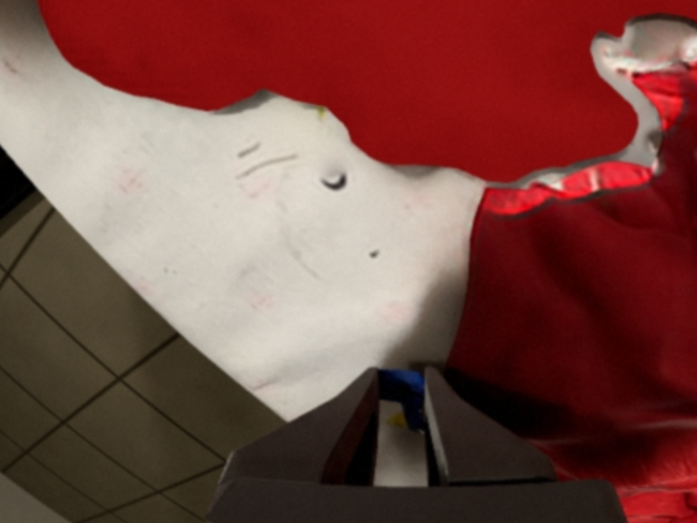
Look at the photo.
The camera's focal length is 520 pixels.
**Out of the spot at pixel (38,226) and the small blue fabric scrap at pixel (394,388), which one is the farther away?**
The spot at pixel (38,226)

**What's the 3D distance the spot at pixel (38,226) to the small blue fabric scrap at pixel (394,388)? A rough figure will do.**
1.3 m

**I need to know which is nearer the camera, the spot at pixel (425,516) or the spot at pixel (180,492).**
The spot at pixel (425,516)

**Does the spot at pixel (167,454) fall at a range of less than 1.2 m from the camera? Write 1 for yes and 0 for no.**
0

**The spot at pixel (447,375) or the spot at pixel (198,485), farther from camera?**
The spot at pixel (198,485)

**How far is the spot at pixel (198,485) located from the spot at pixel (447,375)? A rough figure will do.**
1.8 m

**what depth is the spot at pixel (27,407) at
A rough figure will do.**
1.6 m

